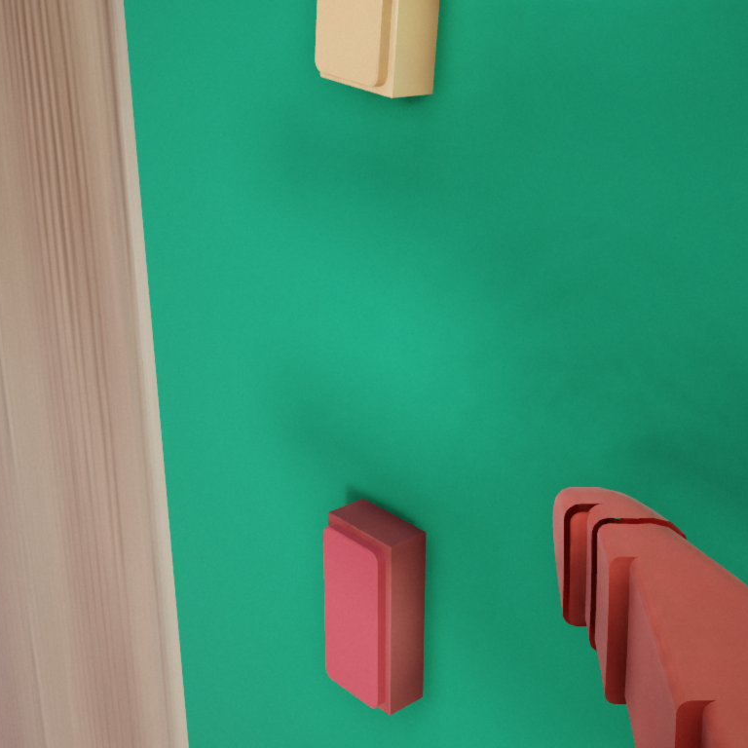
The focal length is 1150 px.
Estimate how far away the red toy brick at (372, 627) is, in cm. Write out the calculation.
Actual size ≈ 3.4 cm
Edges: (371, 707), (375, 504)
Size in the image = √((375 - 371)² + (707 - 504)²) = 203 px
Distance from the camera = focal length × actual size / size in the image = 1150 × 3.4 / 203 = 19.3 cm
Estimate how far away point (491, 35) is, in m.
0.150
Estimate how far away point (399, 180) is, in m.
0.170
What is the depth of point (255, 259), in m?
0.203
